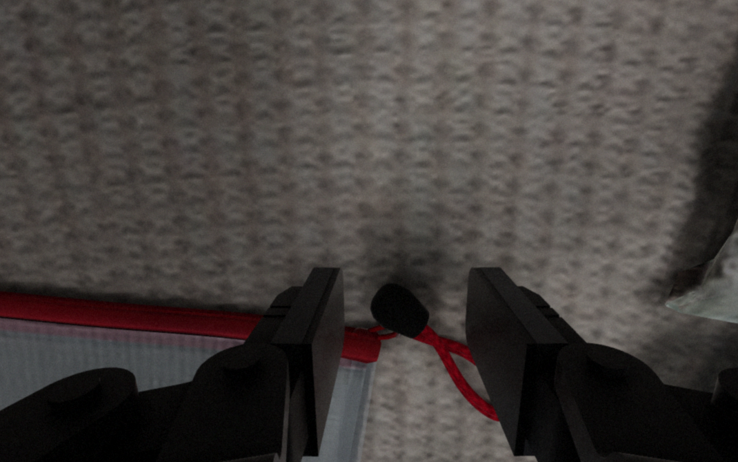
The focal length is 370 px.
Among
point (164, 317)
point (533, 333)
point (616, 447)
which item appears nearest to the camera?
point (616, 447)

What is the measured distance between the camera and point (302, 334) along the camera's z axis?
0.061 metres

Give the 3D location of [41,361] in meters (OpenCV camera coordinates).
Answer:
(-0.104, 0.041, 0.121)

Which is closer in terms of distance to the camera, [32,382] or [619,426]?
[619,426]

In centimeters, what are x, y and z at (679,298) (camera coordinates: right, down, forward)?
(9.1, 2.0, 10.4)

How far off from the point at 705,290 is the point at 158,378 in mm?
169

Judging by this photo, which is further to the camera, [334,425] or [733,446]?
[334,425]

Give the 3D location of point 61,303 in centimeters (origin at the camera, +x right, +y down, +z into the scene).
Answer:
(-9.3, 2.2, 11.6)

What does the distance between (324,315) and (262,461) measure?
38 millimetres

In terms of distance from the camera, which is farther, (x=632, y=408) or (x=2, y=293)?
(x=2, y=293)

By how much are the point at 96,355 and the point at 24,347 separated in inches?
0.87

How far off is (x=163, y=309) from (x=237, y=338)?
2.4 centimetres

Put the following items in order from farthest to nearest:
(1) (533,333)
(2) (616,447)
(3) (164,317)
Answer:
(3) (164,317)
(1) (533,333)
(2) (616,447)

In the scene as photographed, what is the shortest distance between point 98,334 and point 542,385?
128mm

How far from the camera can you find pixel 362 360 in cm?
11.8

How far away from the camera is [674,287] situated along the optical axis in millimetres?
108

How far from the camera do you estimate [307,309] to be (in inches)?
2.74

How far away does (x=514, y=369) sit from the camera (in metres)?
0.062

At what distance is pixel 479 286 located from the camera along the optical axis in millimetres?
83

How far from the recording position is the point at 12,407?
1.77 inches

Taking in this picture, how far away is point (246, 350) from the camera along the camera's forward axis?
5.2 centimetres

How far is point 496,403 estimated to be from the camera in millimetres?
72

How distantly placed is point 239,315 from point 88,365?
0.169ft
